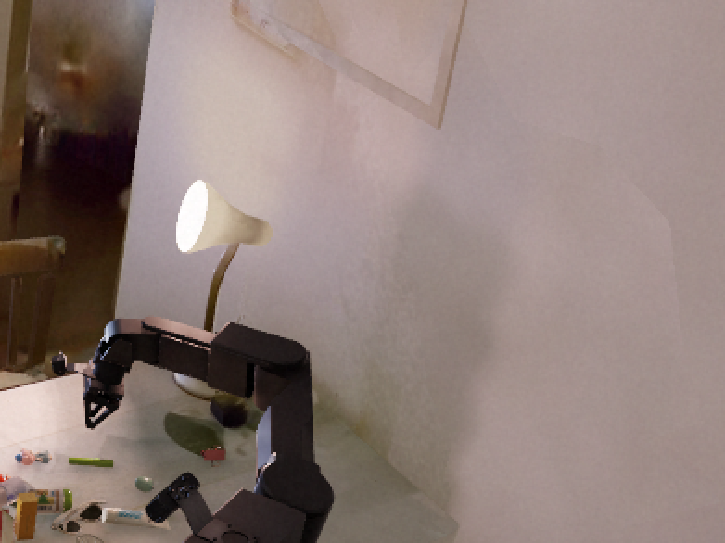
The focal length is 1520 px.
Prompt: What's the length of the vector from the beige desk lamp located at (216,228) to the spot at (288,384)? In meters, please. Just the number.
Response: 0.5

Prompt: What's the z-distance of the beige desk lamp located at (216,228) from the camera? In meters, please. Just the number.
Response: 2.9

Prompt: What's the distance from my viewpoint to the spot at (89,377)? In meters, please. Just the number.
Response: 2.7

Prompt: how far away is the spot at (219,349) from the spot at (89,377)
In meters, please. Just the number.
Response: 0.3

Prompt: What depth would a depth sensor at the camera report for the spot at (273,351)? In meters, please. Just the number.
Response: 2.6

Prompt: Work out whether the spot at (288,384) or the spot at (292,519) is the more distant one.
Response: spot at (288,384)

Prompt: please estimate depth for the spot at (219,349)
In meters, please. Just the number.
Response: 2.6

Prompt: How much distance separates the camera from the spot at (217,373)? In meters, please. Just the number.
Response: 2.7

